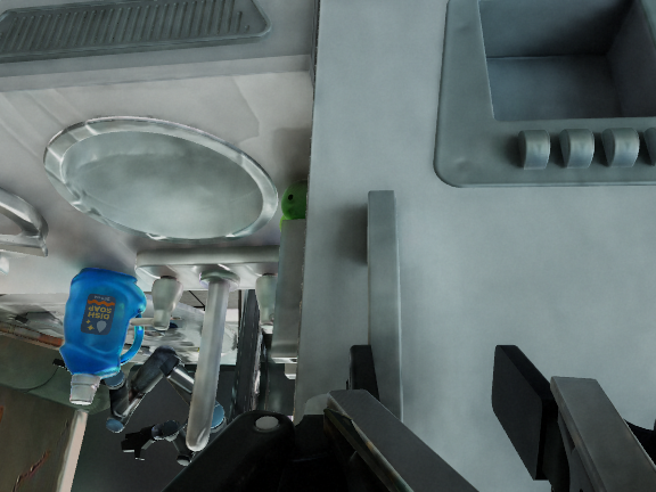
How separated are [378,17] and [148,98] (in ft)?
0.45

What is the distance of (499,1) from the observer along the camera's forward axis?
280mm

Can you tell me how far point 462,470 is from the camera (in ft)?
0.58

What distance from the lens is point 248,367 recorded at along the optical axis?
2.04 metres

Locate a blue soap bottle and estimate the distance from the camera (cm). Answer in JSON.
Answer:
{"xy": [98, 322], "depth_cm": 50.0}

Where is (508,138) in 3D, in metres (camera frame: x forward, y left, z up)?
(0.237, -0.081, 0.048)

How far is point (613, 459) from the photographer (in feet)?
0.29

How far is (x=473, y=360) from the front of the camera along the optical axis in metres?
0.19

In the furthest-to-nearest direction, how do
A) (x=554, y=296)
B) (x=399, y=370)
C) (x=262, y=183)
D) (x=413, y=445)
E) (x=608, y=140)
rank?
(x=262, y=183)
(x=608, y=140)
(x=554, y=296)
(x=399, y=370)
(x=413, y=445)

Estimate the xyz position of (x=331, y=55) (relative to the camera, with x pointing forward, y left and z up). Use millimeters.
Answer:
(271, -2, 98)

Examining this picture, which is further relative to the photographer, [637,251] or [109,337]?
[109,337]

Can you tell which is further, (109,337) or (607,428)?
(109,337)

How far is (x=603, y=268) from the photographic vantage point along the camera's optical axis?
206 mm

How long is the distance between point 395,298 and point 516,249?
2.61 inches

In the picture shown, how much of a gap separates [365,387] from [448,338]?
0.07 meters

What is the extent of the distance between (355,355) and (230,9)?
248mm

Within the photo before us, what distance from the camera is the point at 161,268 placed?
48.0cm

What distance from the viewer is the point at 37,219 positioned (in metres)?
0.43

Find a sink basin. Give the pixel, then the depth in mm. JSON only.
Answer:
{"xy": [148, 171], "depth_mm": 451}
